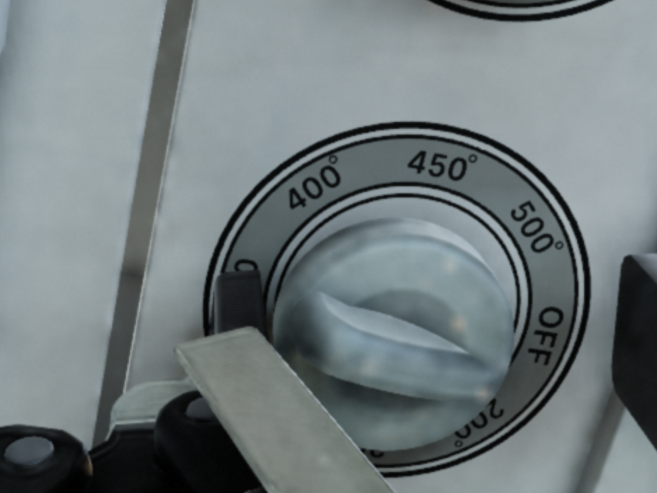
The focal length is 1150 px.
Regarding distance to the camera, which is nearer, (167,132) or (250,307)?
(250,307)

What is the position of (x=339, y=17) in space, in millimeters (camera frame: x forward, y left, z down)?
(160, -1, -31)

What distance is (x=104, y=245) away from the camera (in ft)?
0.545

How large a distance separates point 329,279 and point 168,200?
0.086 feet

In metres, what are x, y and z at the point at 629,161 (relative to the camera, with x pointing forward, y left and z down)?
(0.172, -0.044, -0.012)

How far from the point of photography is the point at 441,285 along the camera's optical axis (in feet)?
0.540

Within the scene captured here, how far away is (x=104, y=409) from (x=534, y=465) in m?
0.214

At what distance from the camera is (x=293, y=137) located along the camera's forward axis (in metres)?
0.165

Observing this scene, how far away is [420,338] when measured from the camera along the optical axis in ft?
0.543

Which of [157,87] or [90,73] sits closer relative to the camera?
[90,73]

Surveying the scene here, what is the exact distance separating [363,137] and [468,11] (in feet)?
0.074

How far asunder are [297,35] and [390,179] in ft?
0.082

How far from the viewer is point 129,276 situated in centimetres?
48.1

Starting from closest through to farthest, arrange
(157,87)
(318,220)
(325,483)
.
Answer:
1. (325,483)
2. (318,220)
3. (157,87)

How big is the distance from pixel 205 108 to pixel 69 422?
0.177 ft

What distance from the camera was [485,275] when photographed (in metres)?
0.166

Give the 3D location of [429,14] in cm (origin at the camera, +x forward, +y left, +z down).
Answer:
(16.1, -1.4, -3.2)

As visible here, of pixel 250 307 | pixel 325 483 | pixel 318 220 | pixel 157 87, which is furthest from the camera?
pixel 157 87

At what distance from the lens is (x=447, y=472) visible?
7.40 inches

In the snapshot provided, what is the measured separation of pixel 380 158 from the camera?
0.167m

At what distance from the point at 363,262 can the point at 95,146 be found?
0.041 meters

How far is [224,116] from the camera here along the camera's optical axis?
0.534ft
